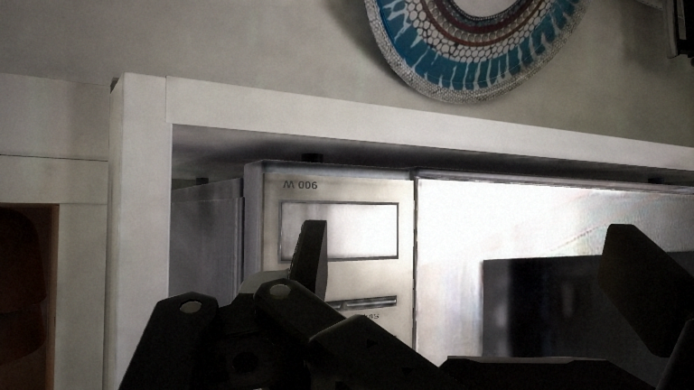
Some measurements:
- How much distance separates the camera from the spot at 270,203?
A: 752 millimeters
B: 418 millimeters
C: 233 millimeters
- C
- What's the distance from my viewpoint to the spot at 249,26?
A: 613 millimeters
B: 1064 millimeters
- A
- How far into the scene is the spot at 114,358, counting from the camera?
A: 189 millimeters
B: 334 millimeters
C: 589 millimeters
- A
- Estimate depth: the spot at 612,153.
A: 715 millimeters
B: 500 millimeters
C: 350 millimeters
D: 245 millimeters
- C
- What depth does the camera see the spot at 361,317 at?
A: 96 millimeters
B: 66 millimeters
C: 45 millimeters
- A
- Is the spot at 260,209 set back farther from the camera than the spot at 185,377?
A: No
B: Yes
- B
